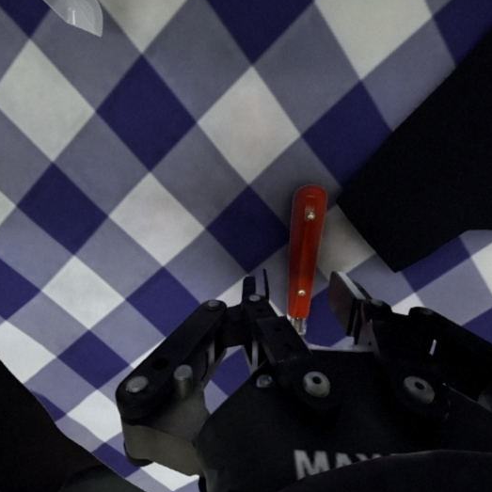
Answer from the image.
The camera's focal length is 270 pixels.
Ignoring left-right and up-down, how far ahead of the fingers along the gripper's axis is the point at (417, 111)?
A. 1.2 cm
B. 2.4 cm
A
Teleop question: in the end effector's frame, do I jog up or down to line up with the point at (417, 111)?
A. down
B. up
B
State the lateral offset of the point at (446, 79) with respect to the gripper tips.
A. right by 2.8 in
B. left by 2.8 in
A
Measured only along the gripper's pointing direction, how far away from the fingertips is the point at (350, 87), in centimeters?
1.6 cm.
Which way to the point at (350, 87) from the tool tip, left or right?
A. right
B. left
A
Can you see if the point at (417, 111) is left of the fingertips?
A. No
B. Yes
A
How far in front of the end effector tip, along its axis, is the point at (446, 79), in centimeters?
1.2 cm.
